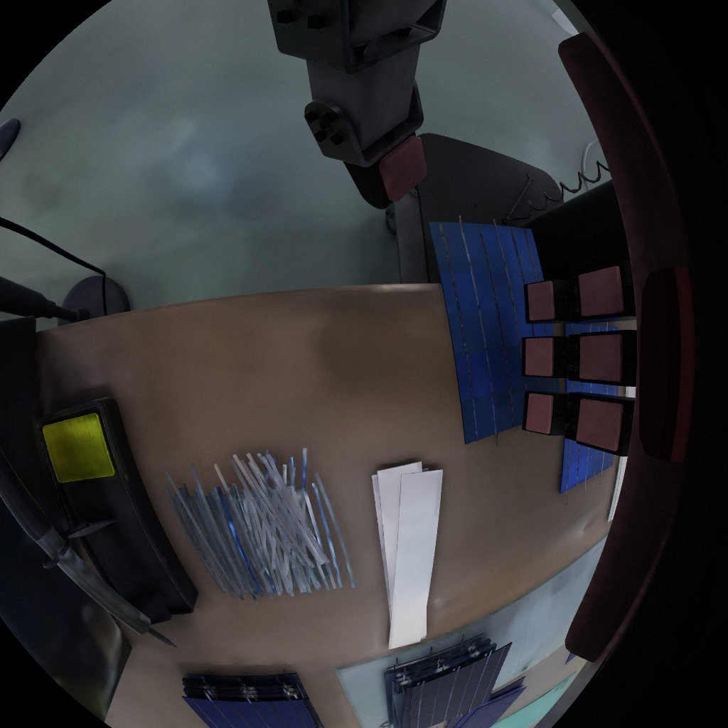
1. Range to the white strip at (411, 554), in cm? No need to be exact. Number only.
18
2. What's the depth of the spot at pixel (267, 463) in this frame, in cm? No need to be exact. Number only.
16
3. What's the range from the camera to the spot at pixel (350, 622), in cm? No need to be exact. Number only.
18
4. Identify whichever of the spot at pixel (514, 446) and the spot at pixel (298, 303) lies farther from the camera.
spot at pixel (514, 446)
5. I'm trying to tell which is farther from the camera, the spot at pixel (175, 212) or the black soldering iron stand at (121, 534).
spot at pixel (175, 212)
